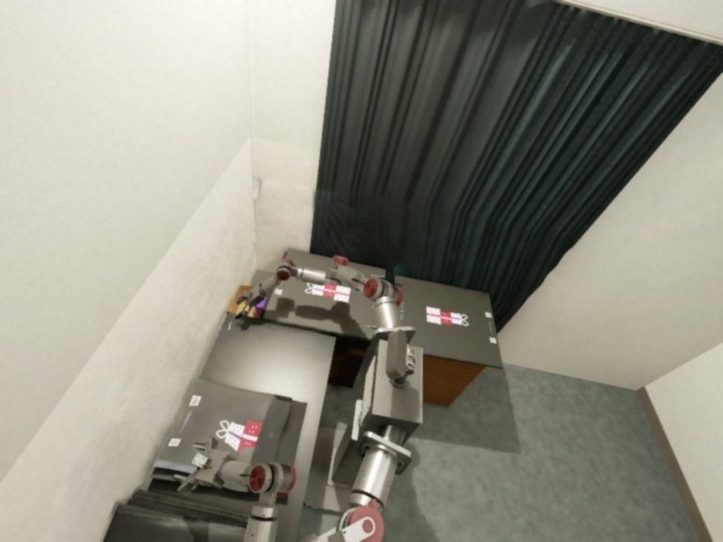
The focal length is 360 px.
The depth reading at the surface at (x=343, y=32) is 1.33 metres.
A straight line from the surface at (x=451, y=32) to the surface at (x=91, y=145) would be 1.19 metres long.
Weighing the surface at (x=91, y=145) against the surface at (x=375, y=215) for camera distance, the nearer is the surface at (x=91, y=145).
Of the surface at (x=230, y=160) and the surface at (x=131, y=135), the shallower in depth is the surface at (x=131, y=135).
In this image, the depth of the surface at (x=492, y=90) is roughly 1.42 metres.
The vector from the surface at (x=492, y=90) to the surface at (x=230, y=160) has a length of 1.10 metres.
